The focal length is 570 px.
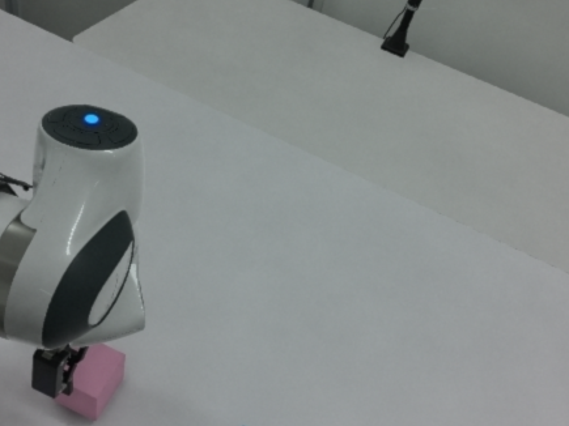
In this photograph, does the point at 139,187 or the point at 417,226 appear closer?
the point at 139,187

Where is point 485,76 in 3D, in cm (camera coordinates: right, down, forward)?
(54.5, -37.1, 152.1)

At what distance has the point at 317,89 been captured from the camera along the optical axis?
1.278 metres

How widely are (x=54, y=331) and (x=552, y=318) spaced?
2.775ft

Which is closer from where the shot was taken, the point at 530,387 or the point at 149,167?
the point at 530,387

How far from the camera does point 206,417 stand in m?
0.719

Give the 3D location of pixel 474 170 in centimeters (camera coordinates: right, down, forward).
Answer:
(40.2, -9.2, 120.5)

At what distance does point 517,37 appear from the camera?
142.7 cm

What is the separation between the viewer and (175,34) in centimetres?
129.9

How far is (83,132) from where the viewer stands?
0.405 m

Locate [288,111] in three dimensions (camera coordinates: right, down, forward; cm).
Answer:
(0.9, -21.6, 119.5)

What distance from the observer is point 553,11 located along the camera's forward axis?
1356 millimetres

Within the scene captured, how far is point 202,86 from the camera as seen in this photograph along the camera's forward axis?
1.184 m

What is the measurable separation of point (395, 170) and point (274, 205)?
0.293 metres

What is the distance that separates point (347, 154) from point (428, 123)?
264mm

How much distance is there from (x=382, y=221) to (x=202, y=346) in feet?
1.364

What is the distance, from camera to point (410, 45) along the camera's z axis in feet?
5.080

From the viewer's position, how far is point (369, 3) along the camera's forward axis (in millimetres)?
1519

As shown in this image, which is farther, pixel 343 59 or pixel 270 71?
pixel 343 59

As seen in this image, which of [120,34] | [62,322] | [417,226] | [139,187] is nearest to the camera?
[62,322]

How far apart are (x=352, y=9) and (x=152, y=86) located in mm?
686

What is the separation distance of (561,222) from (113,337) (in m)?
0.971

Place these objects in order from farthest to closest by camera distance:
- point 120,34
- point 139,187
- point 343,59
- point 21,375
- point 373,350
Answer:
point 343,59, point 120,34, point 373,350, point 21,375, point 139,187
